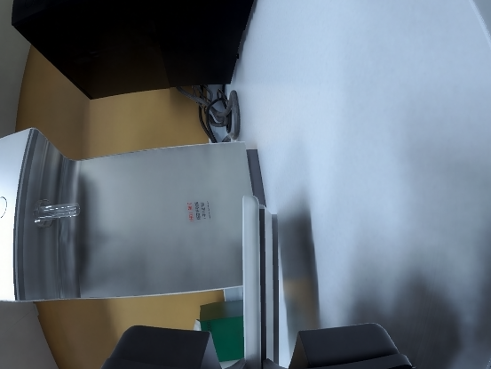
> How far away is the water dispenser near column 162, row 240 from the hand's fingertips in m? Number only.
0.172
> What horizontal-and-vertical displacement aligns the gripper with the grey power cable near column 234, row 95 in m?
left by 0.032, then up by 0.218
> What's the sideways correction so the jaws line up with point column 173, row 221 in m?
left by 0.089
> How much farther forward along the approach axis is the grey power cable near column 234, row 95 than the fingertips in m? Number only.
0.357
> side-to-side offset of point column 133, row 227 from fingertips
(Unit: m)
left by 0.135
